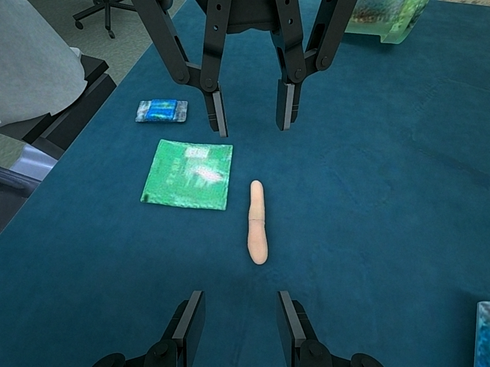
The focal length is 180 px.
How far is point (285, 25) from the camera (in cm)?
10.9
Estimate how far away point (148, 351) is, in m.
0.076
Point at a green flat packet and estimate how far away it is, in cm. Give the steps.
Position in the image: (186, 177)
Edge pixels: (150, 170), (228, 178)
Size in the image = √((228 - 150)² + (178 - 170)²) = 78 px
Physical size ≈ 9.7 cm
Distance = focal length × physical size / size in the image = 180 × 9.7 / 78 = 22.4 cm
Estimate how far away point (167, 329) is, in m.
0.093
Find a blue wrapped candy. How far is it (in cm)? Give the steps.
Position in the image: (173, 113)
Edge pixels: (137, 110), (186, 110)
Size in the image = 186 - 137 = 49 px
Physical size ≈ 6.9 cm
Distance = focal length × physical size / size in the image = 180 × 6.9 / 49 = 25.3 cm
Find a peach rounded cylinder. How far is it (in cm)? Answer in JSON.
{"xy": [257, 187], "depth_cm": 20.5}
